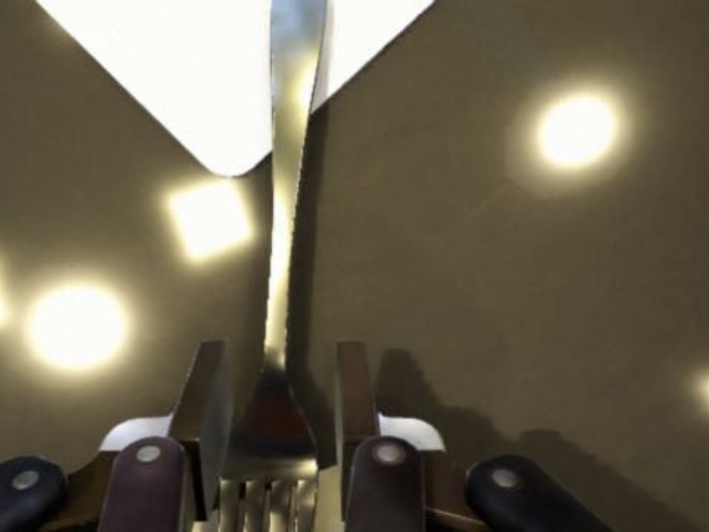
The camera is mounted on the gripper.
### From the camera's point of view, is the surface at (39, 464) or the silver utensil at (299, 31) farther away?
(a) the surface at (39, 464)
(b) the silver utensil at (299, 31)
(b)

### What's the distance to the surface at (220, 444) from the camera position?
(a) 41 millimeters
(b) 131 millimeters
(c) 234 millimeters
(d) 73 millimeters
(b)

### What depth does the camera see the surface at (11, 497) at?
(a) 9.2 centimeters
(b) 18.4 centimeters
(a)

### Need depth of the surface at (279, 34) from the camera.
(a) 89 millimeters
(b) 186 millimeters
(b)

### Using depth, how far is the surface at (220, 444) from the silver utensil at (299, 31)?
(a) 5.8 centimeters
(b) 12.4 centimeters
(b)

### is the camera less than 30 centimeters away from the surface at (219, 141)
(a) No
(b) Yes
(b)

